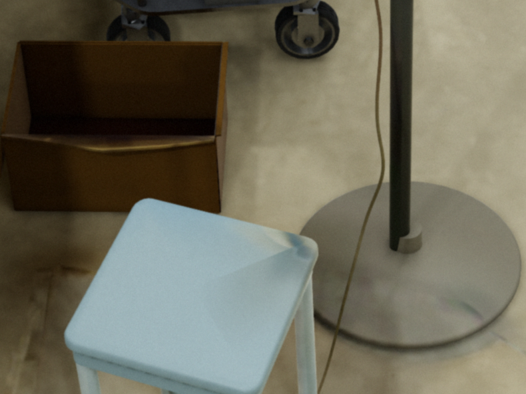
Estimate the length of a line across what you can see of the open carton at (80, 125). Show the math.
Physical size ≈ 45.2 cm
Edge pixels: (2, 125), (226, 127)
Apparent size = √((226 - 2)² + (127 - 125)²) = 224 px
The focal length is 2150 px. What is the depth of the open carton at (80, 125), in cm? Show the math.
Depth = focal length × physical size / apparent size = 2150 × 45.2 / 224 = 433.8 cm
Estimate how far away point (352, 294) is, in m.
4.096
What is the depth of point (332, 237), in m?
4.202
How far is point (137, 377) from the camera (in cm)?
329.2
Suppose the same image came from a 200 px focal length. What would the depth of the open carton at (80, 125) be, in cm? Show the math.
Depth = focal length × physical size / apparent size = 200 × 45.2 / 224 = 40.4 cm
